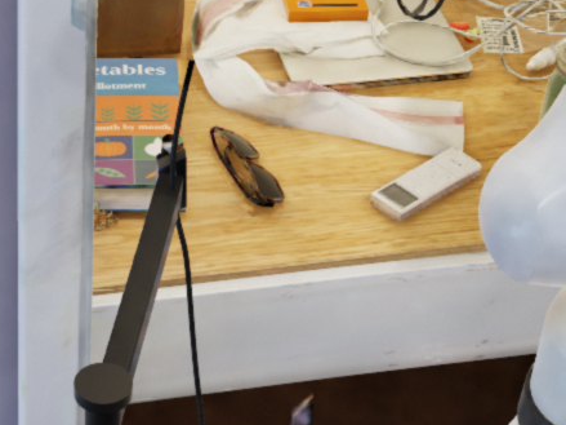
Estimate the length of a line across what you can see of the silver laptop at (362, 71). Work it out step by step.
True size ≈ 21.6 cm
Endpoints: (283, 69), (469, 74)
Apparent size = √((469 - 283)² + (74 - 69)²) = 186 px
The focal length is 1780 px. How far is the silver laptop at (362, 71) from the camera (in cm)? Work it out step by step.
Distance = focal length × true size / apparent size = 1780 × 21.6 / 186 = 206.7 cm
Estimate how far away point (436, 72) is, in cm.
204.8
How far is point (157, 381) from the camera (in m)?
1.841
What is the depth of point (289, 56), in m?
2.059
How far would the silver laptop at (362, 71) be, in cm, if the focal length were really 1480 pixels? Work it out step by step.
Distance = focal length × true size / apparent size = 1480 × 21.6 / 186 = 171.9 cm
